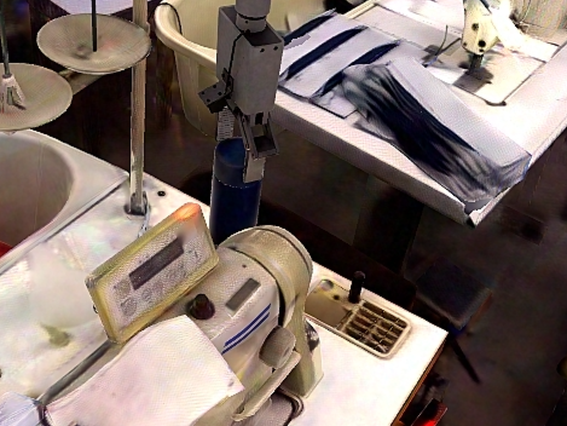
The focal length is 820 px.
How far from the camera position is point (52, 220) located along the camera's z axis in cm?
120.2

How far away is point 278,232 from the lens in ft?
3.093

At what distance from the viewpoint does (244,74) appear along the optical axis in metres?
0.926

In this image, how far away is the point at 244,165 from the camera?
3.329 ft

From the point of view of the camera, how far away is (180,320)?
79.6 cm

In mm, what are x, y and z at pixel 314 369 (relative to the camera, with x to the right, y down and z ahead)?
(39, 192, 1033)

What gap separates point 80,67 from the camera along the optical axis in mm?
895

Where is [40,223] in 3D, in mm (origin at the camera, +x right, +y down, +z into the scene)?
(-414, 16, 1407)

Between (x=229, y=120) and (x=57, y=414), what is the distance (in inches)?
18.61

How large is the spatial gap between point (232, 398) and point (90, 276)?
24.7 cm

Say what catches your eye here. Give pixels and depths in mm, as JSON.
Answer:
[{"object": "thread stand", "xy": [34, 93], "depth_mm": 876}, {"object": "beige parts tray", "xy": [331, 311], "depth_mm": 1132}, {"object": "white paper sheet", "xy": [137, 415], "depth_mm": 732}]

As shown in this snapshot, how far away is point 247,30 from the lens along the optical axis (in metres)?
0.908

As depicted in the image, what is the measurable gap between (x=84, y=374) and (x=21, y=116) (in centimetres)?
27.2

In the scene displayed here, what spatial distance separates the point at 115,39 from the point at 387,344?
0.526 metres

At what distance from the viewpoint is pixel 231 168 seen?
103.6 cm
